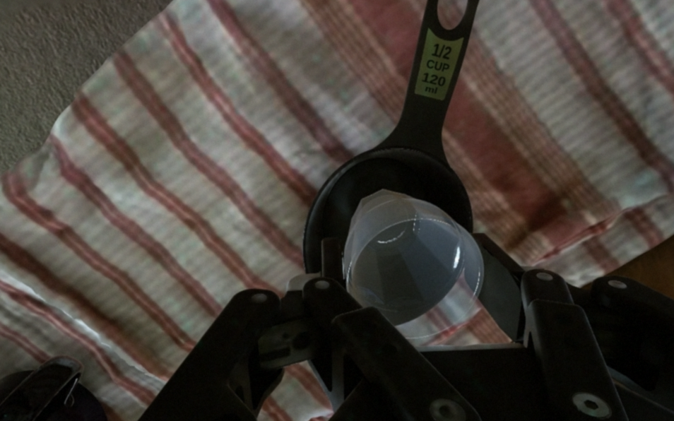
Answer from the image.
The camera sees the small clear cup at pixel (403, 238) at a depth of 20.4 centimetres.
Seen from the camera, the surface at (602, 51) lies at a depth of 21.0 centimetres.
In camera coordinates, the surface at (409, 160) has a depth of 21.0 centimetres.
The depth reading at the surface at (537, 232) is 23.6 centimetres.
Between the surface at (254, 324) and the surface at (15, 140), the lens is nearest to the surface at (254, 324).
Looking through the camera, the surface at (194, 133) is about 20.7 centimetres away.
